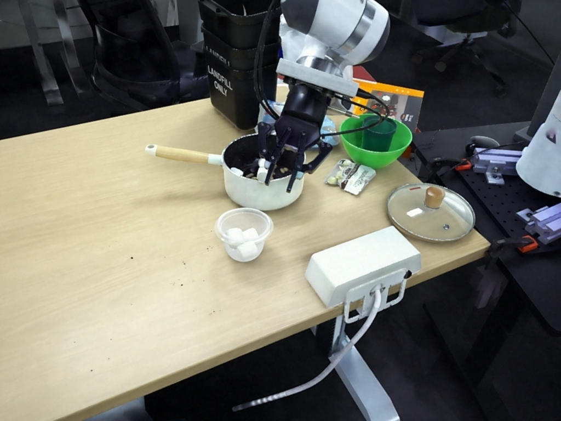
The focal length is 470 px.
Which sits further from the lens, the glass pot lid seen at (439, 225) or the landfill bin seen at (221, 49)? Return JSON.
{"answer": "landfill bin"}
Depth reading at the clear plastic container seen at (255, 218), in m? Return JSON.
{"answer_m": 0.849}
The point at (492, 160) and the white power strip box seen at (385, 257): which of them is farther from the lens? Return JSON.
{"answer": "point at (492, 160)"}
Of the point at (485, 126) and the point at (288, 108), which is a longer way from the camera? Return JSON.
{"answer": "point at (485, 126)"}
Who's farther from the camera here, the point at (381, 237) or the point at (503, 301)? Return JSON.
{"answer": "point at (503, 301)"}
